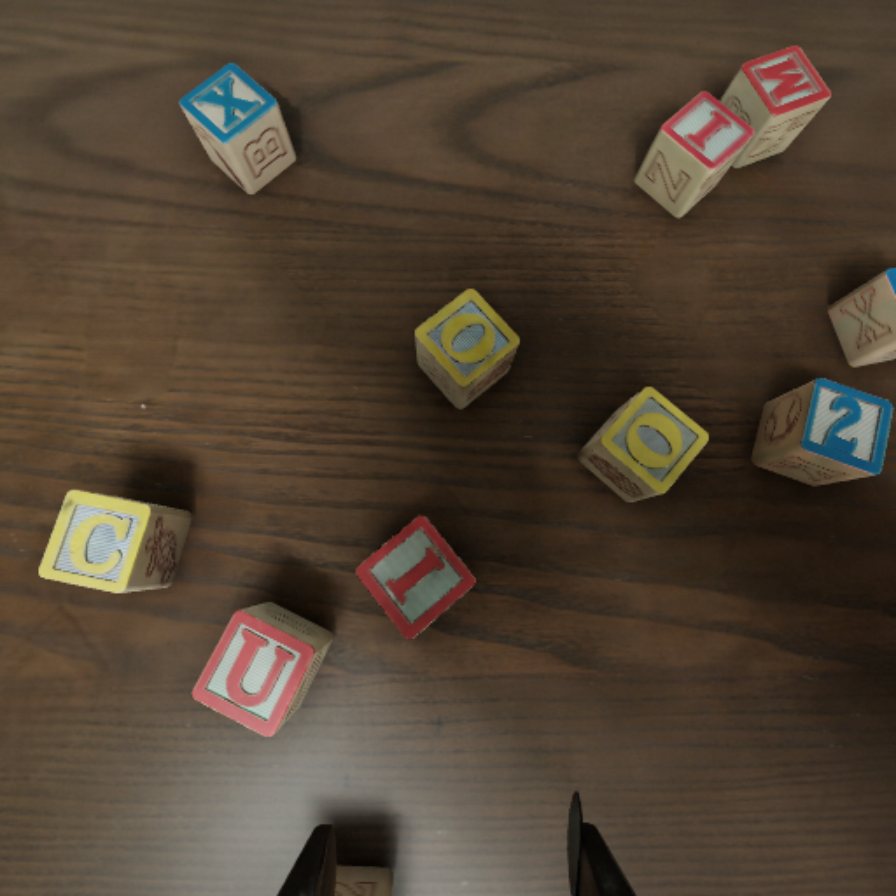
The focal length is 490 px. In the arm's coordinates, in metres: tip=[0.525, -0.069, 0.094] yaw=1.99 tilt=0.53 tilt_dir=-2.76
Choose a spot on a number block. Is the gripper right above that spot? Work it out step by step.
Number block: at (814, 415)
Where the gripper would land: (447, 712)
Offset right in the picture ≈ 0.134 m
Offset up in the picture ≈ 0.108 m
Picture right, in the arm's axes = (cos(yaw), sin(yaw)) = (cos(1.99), sin(1.99)) = (-0.407, 0.913)
Picture up, in the arm's axes = (-sin(yaw), cos(yaw)) = (-0.913, -0.407)
Move = offset right · picture right + offset up · picture up = 0.134 · (-0.407, 0.913) + 0.108 · (-0.913, -0.407) = (-0.153, 0.078) m
Target = tip + move = (0.525, -0.069) + (-0.153, 0.078) = (0.372, 0.009) m
Distance to move = √((-0.153)² + 0.078²) = 0.172 m
Lined up (within 0.02 m)? 0.172 ≥ 0.02, so no
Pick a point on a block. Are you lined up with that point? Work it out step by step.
Block: at (641, 441)
Where the gripper would land: (447, 712)
Offset right in the picture ≈ 0.069 m
Offset up in the picture ≈ 0.098 m
Picture right, in the arm's axes = (cos(yaw), sin(yaw)) = (cos(1.99), sin(1.99)) = (-0.407, 0.913)
Picture up, in the arm's axes = (-sin(yaw), cos(yaw)) = (-0.913, -0.407)
Move = offset right · picture right + offset up · picture up = 0.069 · (-0.407, 0.913) + 0.098 · (-0.913, -0.407) = (-0.118, 0.023) m
Target = tip + move = (0.525, -0.069) + (-0.118, 0.023) = (0.407, -0.046) m
Distance to move = √((-0.118)² + 0.023²) = 0.120 m
Lined up (within 0.02 m)? 0.120 ≥ 0.02, so no
